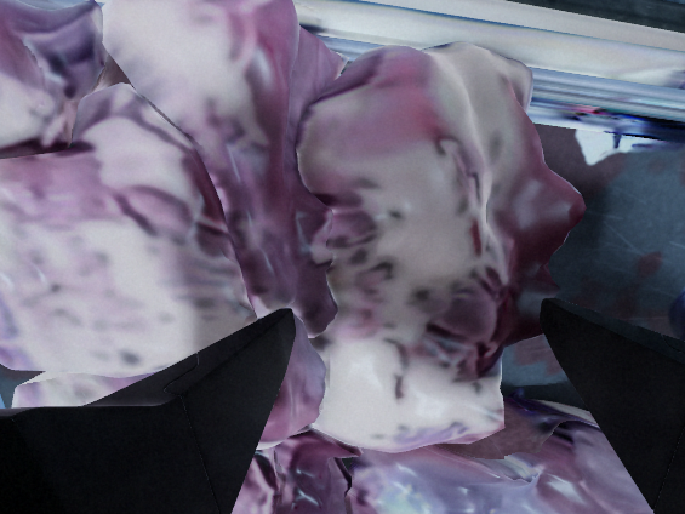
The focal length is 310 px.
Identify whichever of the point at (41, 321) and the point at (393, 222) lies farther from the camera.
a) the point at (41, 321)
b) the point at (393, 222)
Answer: a
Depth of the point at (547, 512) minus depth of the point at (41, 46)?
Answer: 25 millimeters
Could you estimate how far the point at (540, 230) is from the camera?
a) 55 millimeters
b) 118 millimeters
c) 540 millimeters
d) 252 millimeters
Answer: b
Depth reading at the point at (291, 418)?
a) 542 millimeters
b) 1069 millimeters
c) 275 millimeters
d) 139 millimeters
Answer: d
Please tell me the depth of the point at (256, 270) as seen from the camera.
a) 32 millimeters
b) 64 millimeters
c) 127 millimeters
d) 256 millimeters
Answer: c
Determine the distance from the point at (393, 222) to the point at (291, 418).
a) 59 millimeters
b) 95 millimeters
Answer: b
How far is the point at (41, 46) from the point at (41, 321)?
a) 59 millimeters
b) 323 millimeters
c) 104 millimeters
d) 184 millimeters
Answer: c
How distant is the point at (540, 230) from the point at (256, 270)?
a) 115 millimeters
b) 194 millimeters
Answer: a
